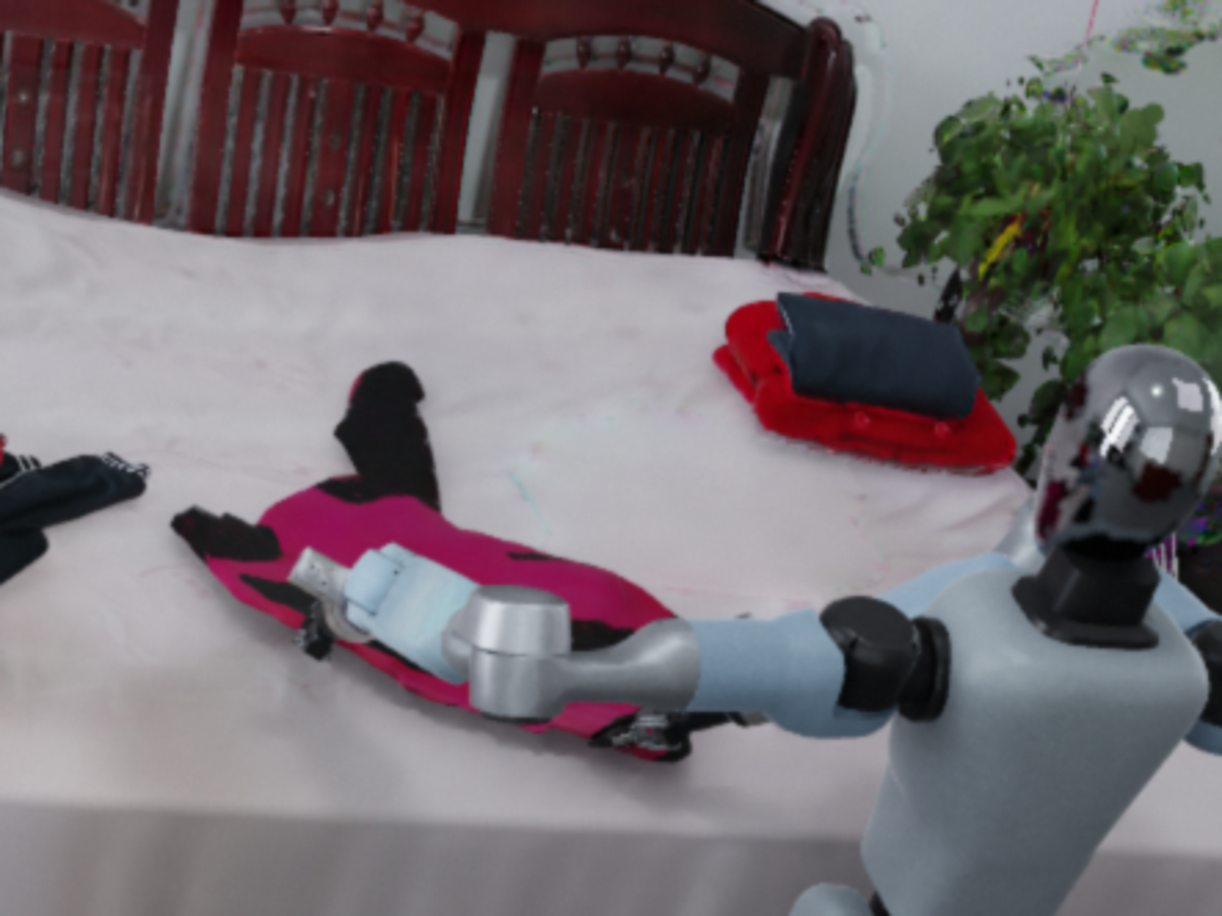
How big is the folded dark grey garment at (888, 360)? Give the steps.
True size ≈ 32.2 cm
Endpoints: (766, 341), (981, 375)
Apparent size = √((981 − 766)² + (375 − 341)²) = 218 px
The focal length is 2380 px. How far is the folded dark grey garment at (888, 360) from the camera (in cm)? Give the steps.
Distance = focal length × true size ÷ apparent size = 2380 × 32.2 ÷ 218 = 351.5 cm
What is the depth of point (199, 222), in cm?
377.8
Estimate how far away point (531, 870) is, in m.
2.694
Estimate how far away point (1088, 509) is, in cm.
220.7
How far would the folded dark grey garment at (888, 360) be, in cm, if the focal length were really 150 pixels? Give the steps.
Distance = focal length × true size ÷ apparent size = 150 × 32.2 ÷ 218 = 22.2 cm
